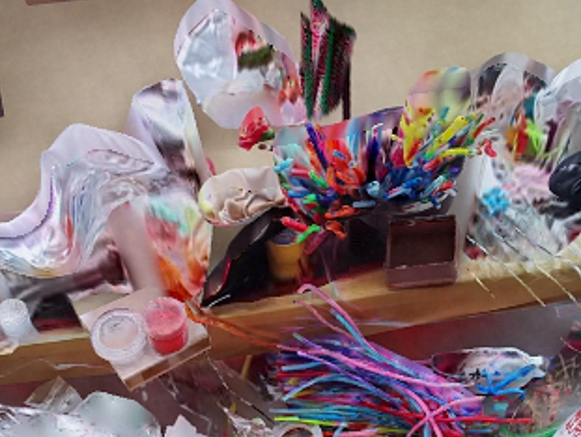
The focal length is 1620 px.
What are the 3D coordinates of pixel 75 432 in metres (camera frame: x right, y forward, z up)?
(-0.301, 2.252, -0.300)

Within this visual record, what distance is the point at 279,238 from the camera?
7.479 feet

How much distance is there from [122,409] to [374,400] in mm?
357

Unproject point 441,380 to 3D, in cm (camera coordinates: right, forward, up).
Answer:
(21.3, 227.9, -22.7)

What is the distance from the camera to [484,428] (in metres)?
2.245

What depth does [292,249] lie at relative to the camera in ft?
7.499

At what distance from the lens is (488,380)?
2.253 m

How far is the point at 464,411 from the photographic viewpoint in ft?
7.339

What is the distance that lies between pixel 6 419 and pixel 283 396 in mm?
392

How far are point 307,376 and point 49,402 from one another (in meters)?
0.372

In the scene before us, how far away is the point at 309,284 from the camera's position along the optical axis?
226.6cm

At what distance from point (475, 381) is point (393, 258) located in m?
0.209

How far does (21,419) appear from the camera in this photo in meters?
2.264

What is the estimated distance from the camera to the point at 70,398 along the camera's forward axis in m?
2.308
